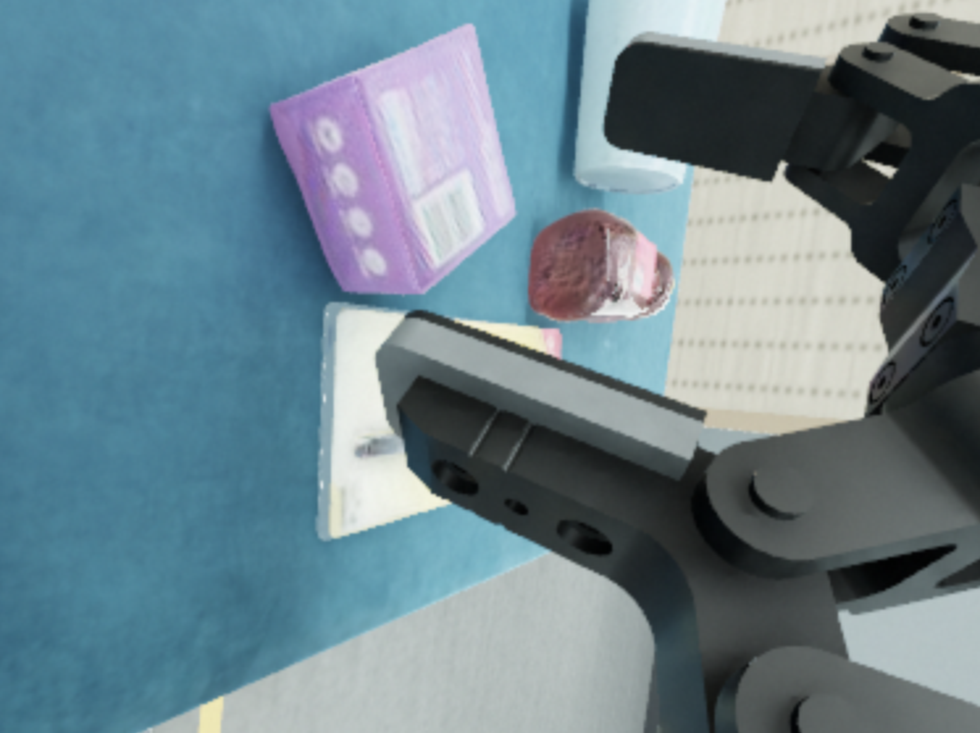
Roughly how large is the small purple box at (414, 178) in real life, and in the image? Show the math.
Actual span ~ 6.9 cm
Edge pixels: (369, 65), (451, 270)
Apparent span = sqrt((451 - 369)**2 + (270 - 65)**2) = 221 px
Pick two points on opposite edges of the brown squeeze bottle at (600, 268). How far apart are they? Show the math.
Actual span ~ 6.3 cm
Edge pixels: (600, 210), (600, 323)
Apparent span = 323 - 210 = 113 px
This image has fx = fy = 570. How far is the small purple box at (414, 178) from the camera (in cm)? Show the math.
Depth = focal length * actual span / apparent span = 570 * 6.9 / 221 = 17.8 cm
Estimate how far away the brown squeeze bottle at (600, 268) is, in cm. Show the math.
Depth = focal length * actual span / apparent span = 570 * 6.3 / 113 = 31.8 cm
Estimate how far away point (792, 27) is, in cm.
75.4
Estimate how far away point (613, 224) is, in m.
0.310
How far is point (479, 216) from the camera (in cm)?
21.5
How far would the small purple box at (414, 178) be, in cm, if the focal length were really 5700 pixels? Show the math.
Depth = focal length * actual span / apparent span = 5700 * 6.9 / 221 = 178.0 cm
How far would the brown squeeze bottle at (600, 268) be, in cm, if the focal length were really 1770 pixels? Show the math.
Depth = focal length * actual span / apparent span = 1770 * 6.3 / 113 = 98.7 cm
